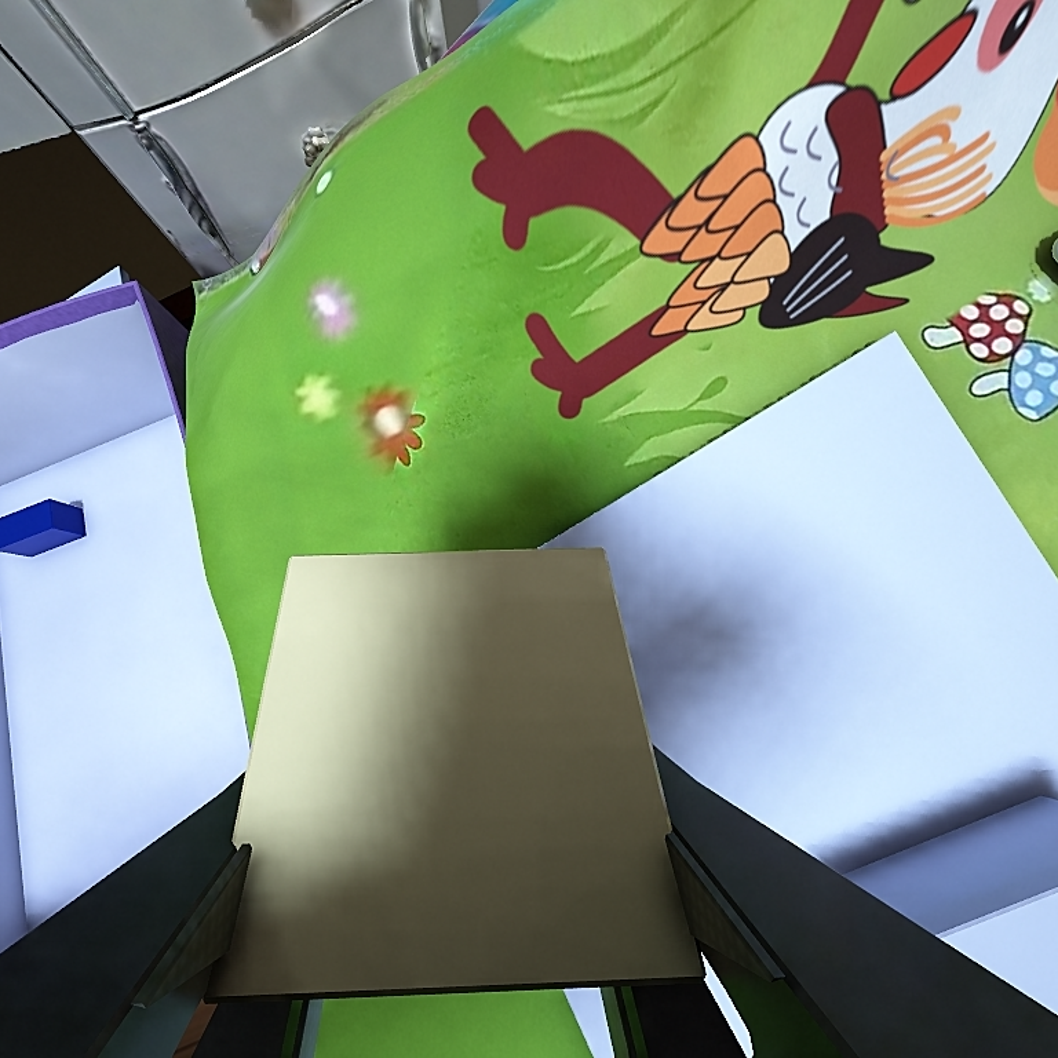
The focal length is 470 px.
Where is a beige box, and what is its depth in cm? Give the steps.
Pixel: (484, 781)
Edges: (244, 780), (655, 762)
Span in pixels = sqrt((655 - 244)**2 + (780 - 762)**2) = 411 px
Actual span ~ 4.9 cm
Depth = focal length * actual span / span in pixels = 470 * 4.9 / 411 = 5.6 cm
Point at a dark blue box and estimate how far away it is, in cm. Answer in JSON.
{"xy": [44, 521], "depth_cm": 33.2}
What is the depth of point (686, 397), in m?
0.205
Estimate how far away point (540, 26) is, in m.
0.159
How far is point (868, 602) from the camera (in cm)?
16.7
